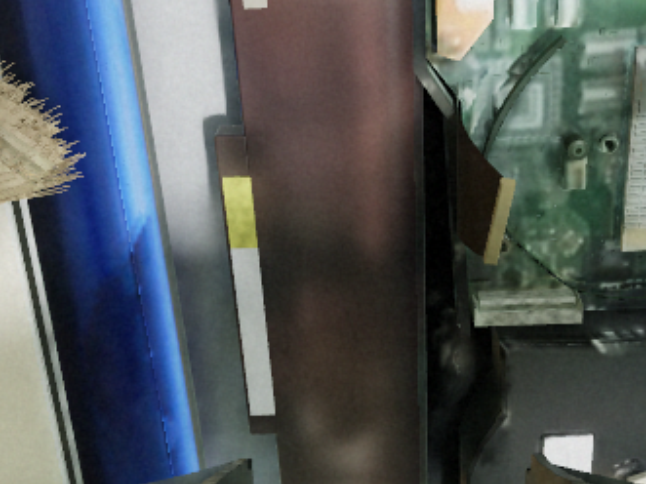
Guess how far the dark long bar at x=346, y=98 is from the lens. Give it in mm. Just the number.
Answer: 208
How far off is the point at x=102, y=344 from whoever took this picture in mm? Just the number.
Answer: 238
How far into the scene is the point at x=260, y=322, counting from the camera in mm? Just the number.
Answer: 237
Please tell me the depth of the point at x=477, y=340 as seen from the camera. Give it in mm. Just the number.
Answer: 258
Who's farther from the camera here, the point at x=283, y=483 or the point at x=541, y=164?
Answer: point at x=283, y=483
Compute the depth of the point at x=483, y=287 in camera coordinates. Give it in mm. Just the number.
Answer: 243
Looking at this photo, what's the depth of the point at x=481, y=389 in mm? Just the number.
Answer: 263
